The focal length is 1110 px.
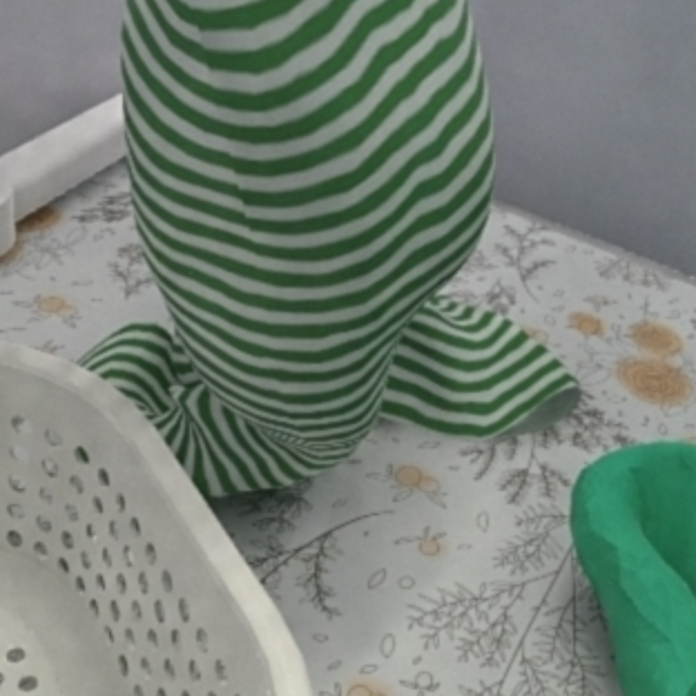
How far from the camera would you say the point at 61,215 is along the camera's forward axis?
63.2cm

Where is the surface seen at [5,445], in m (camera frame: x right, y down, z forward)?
(-0.115, 0.033, 0.383)

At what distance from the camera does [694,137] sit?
66.9cm

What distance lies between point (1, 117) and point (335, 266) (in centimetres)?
42.2

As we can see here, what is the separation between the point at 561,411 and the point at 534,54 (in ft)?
0.936

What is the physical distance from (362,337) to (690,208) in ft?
1.397

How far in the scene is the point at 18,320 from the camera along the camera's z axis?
1.783 ft

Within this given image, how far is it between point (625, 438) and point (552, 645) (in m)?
0.141

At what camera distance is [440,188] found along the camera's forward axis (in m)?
0.322

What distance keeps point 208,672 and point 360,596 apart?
0.392ft

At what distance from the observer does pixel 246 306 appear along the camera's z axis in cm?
32.0

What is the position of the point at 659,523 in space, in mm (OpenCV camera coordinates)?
(115, 65, 403)

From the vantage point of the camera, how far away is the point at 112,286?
577mm

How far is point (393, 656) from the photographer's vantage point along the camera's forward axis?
399 millimetres

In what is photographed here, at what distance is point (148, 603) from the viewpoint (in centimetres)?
34.0

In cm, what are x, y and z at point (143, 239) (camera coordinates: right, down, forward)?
(-6.1, -3.3, 33.5)

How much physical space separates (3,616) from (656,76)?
1.597 feet

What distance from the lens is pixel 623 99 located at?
0.684m
